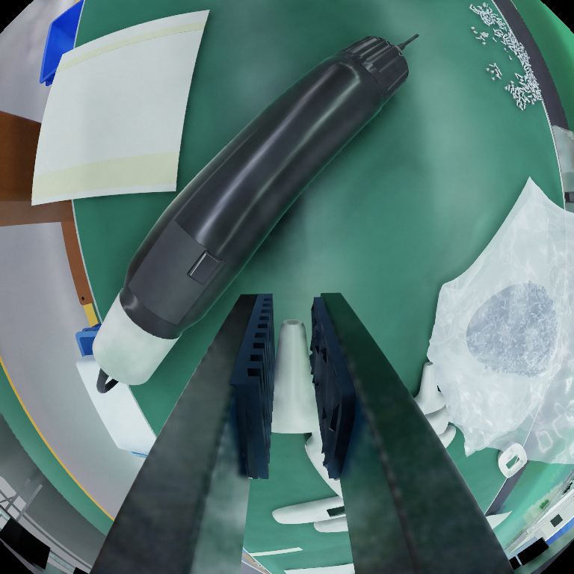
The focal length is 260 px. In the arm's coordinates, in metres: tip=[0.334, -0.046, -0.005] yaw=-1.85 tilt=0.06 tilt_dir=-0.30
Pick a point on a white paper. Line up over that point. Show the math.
White paper: pixel (137, 122)
Spot straight below the gripper: (289, 286)
Offset right in the image ≈ -0.082 m
Offset up in the image ≈ 0.095 m
Image right, in the arm's axes = (cos(yaw), sin(yaw)) = (cos(-1.85), sin(-1.85)) = (-0.276, -0.961)
Image up, in the arm's axes = (-sin(yaw), cos(yaw)) = (0.961, -0.276)
Move = offset right * image right + offset up * image up = -0.082 * (-0.276, -0.961) + 0.095 * (0.961, -0.276) = (0.114, 0.053) m
New position = tip + move = (0.334, -0.046) + (0.114, 0.053) = (0.448, 0.007) m
Length of the move = sqrt(0.114^2 + 0.053^2) = 0.126 m
Lined up before moving (within 0.02 m)? 0.126 >= 0.02, so no
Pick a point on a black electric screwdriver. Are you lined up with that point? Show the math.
Black electric screwdriver: pixel (257, 164)
Spot straight below the gripper: (289, 286)
Offset right in the image ≈ -0.011 m
Offset up in the image ≈ 0.052 m
Image right, in the arm's axes = (cos(yaw), sin(yaw)) = (cos(-1.85), sin(-1.85)) = (-0.276, -0.961)
Image up, in the arm's axes = (-sin(yaw), cos(yaw)) = (0.961, -0.276)
Move = offset right * image right + offset up * image up = -0.011 * (-0.276, -0.961) + 0.052 * (0.961, -0.276) = (0.053, -0.004) m
New position = tip + move = (0.334, -0.046) + (0.053, -0.004) = (0.387, -0.050) m
Length of the move = sqrt(0.053^2 + (-0.004)^2) = 0.053 m
Lined up (within 0.02 m)? 0.053 >= 0.02, so no
